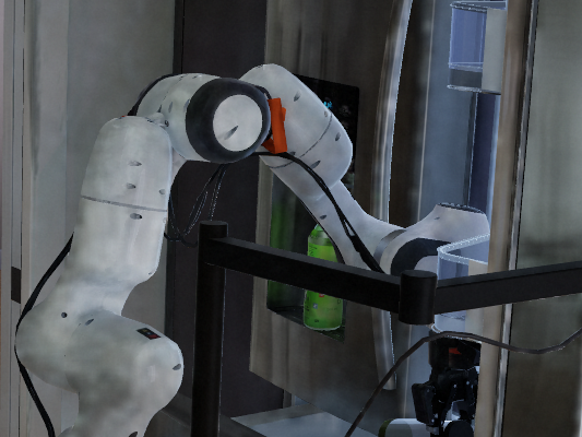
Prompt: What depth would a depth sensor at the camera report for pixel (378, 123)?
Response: 7.8 ft

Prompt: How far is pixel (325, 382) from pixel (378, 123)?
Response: 1.6 ft

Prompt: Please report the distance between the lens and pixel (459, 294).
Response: 4.8 ft

